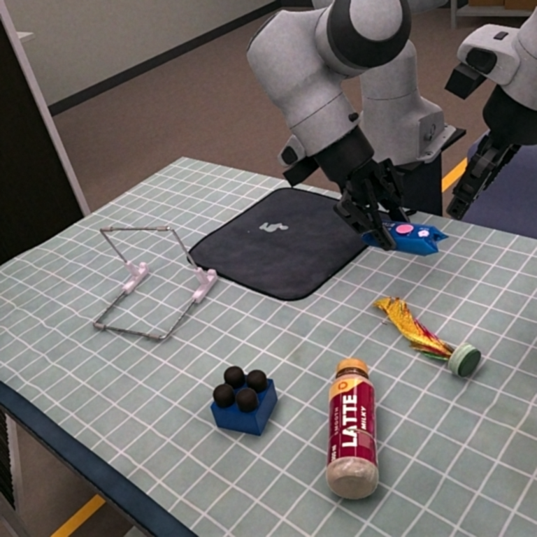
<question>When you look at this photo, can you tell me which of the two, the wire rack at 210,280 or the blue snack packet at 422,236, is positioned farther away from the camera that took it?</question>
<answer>the wire rack</answer>
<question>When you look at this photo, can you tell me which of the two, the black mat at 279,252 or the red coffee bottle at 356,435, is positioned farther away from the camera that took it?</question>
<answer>the black mat</answer>
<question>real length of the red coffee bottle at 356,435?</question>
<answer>about 15.7 cm</answer>
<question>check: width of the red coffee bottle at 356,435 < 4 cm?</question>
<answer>no</answer>
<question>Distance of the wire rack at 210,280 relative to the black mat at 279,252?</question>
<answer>about 13.6 cm</answer>
